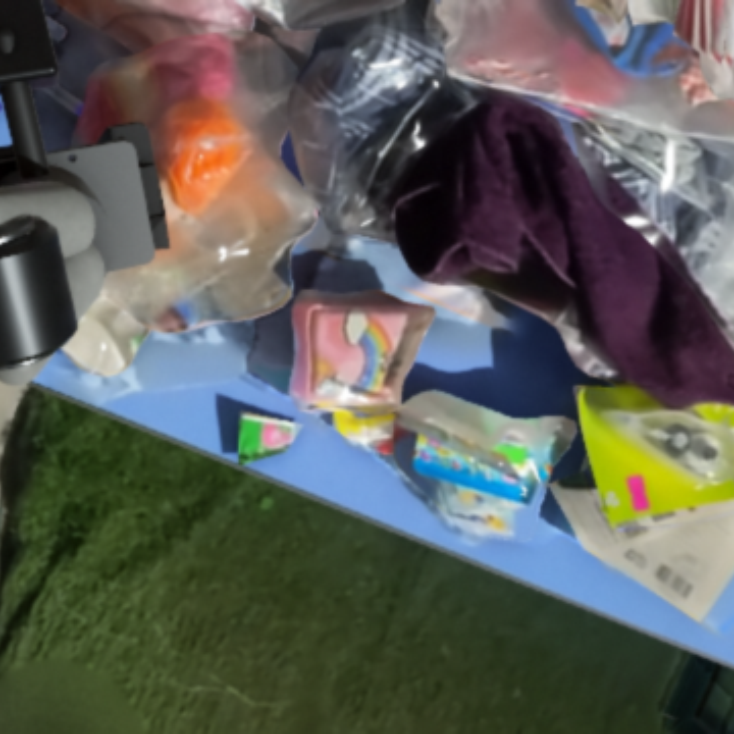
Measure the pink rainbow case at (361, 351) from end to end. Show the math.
Physical size: about 8.0 cm
Edges: (293, 350), (417, 353)
Apparent size = sqrt((417 - 293)^2 + (353 - 350)^2) = 124 px
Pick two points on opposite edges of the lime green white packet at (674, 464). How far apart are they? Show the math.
Physical size: about 13.0 cm
Edges: (611, 564), (714, 401)
Apparent size = sqrt((714 - 611)^2 + (564 - 401)^2) = 193 px
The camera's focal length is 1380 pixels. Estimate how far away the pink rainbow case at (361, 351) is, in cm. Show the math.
Distance from the camera = focal length * physical size / apparent size = 1380 * 8.0 / 124 = 89.0 cm
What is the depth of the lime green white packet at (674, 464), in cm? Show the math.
Distance from the camera = focal length * physical size / apparent size = 1380 * 13.0 / 193 = 93.0 cm
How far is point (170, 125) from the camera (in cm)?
82.6
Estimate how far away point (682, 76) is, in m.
0.885
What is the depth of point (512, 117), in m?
0.859
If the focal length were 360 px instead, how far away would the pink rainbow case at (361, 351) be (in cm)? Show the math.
Distance from the camera = focal length * physical size / apparent size = 360 * 8.0 / 124 = 23.2 cm
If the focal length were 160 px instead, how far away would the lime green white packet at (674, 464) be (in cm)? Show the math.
Distance from the camera = focal length * physical size / apparent size = 160 * 13.0 / 193 = 10.8 cm
